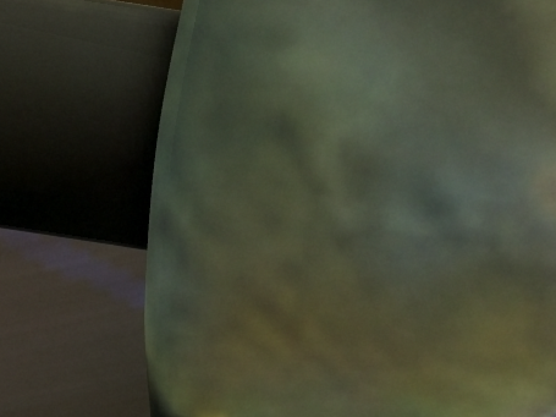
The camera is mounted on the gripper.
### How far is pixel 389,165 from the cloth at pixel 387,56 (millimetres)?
8 mm

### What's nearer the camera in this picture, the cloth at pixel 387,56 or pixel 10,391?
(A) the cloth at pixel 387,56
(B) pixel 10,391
(A)

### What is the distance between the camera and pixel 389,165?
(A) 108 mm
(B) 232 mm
(A)

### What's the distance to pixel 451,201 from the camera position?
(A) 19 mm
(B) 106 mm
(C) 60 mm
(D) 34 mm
(B)

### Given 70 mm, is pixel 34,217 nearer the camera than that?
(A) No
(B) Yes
(A)

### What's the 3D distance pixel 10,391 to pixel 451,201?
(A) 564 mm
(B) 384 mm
(B)

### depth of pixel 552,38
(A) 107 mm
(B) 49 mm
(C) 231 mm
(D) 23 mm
(A)

